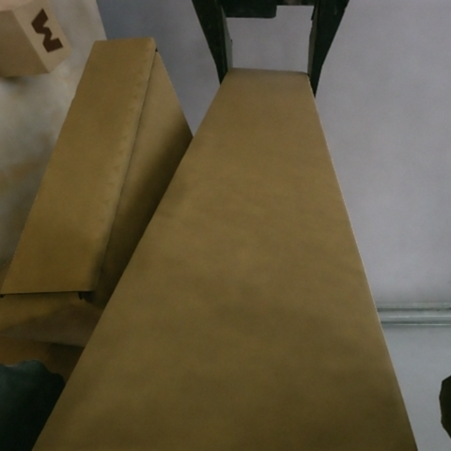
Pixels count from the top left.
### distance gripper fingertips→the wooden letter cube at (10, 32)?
about 19.5 centimeters

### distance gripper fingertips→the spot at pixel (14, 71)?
about 20.1 centimeters

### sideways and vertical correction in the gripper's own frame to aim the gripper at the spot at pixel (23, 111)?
14.3 centimeters left, then 8.2 centimeters up

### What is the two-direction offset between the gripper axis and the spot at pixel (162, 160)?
5.1 centimeters left, then 5.2 centimeters up

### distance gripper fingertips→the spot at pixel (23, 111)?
about 20.9 centimeters

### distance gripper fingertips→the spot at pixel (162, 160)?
about 12.2 centimeters

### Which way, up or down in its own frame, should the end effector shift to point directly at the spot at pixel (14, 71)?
up

